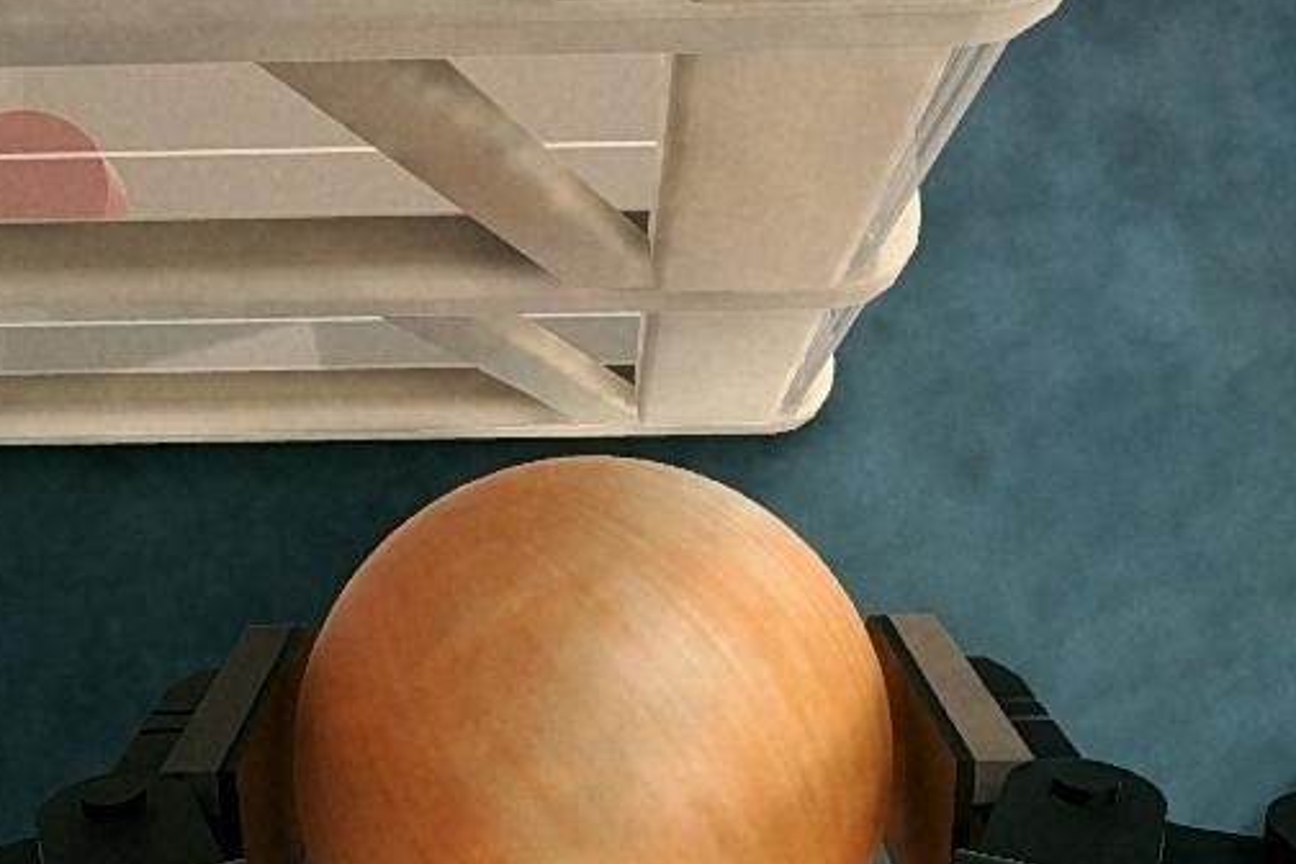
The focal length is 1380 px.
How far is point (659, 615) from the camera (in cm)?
12.1
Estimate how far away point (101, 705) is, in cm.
22.5
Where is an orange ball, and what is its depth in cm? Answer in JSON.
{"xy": [590, 759], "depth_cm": 11.7}
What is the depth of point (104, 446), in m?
0.234
